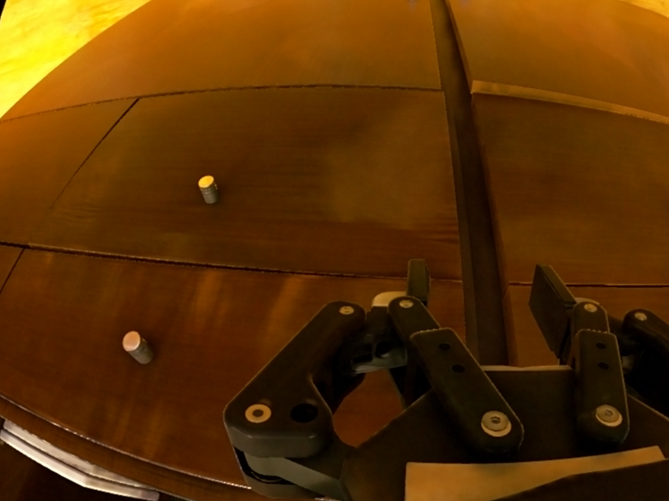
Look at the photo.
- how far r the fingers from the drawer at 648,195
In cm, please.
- 21.4 centimetres
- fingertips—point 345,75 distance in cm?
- 29.7 centimetres
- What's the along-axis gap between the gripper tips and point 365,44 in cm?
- 33.5 centimetres
